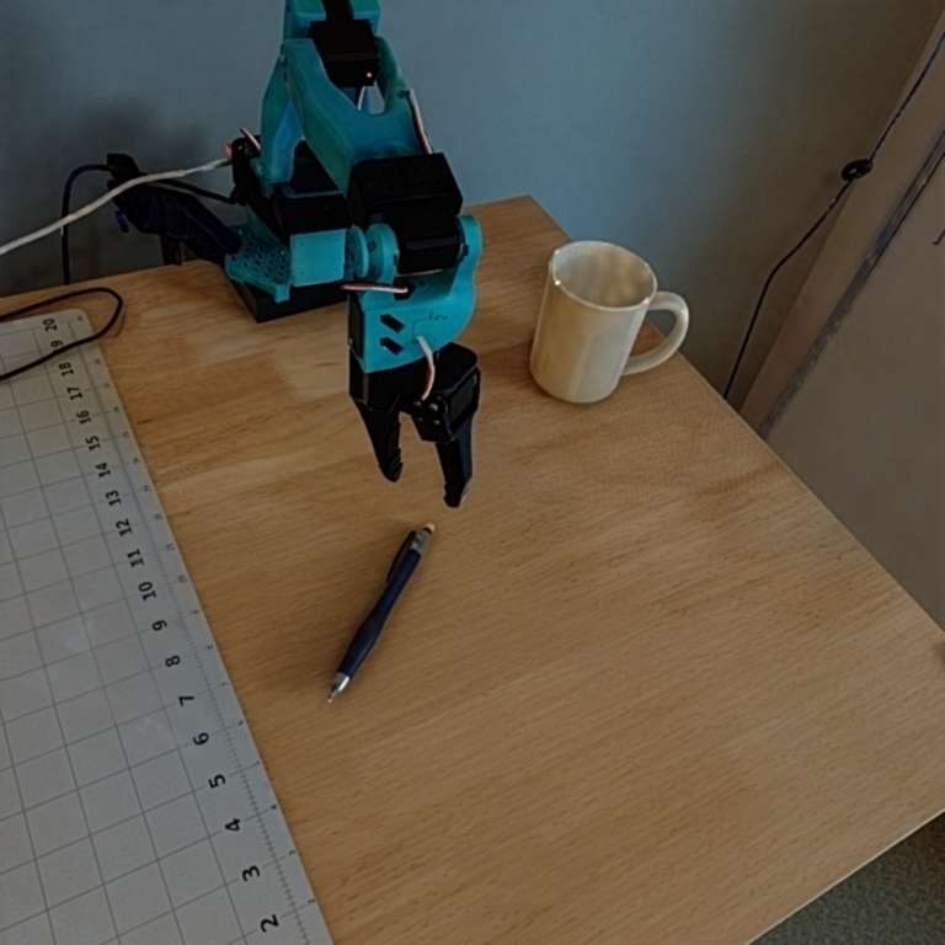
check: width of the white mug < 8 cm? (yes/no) No.
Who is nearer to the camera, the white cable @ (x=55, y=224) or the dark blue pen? The dark blue pen.
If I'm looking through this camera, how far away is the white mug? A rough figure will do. 69 cm.
